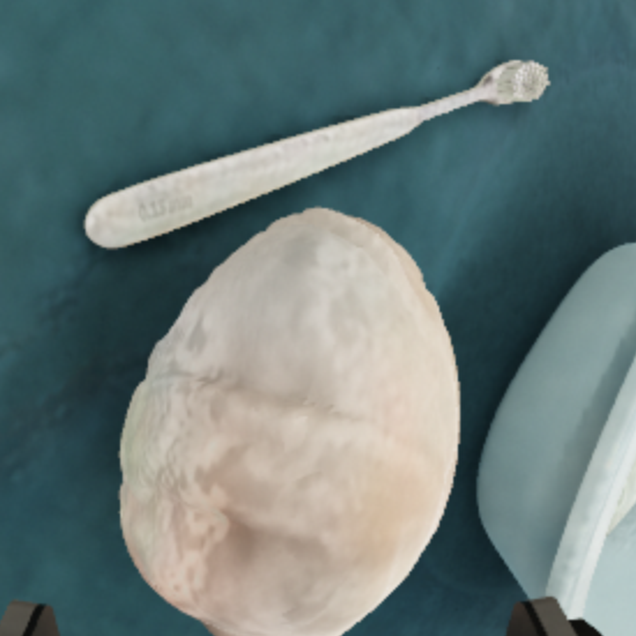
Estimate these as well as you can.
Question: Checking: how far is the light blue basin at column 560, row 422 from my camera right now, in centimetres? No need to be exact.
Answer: The camera is 25 centimetres from the light blue basin at column 560, row 422.

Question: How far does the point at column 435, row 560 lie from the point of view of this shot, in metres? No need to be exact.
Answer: The camera is 0.30 metres from the point at column 435, row 560.

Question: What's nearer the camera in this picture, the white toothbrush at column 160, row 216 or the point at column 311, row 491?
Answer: The point at column 311, row 491 is closer to the camera.

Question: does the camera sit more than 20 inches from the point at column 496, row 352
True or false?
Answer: false

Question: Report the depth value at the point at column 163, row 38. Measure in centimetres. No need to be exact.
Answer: Roughly 16 centimetres.

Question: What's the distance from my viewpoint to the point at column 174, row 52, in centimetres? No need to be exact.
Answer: About 17 centimetres.

